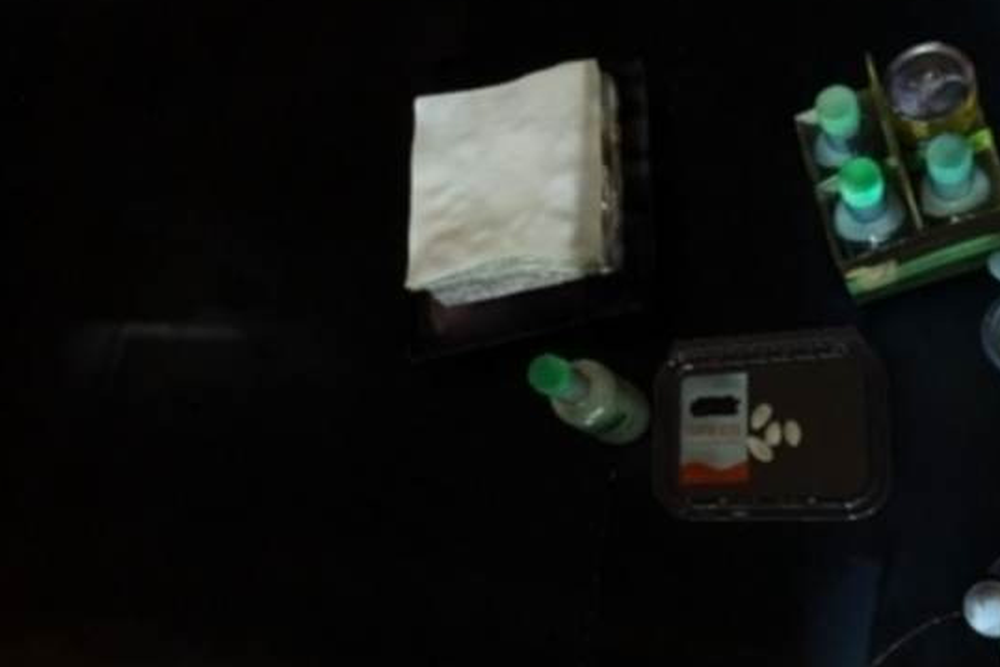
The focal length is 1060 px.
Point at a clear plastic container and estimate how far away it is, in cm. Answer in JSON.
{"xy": [718, 370], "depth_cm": 81.1}
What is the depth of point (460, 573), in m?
0.859
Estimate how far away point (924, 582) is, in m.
0.723
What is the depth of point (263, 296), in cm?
100.8
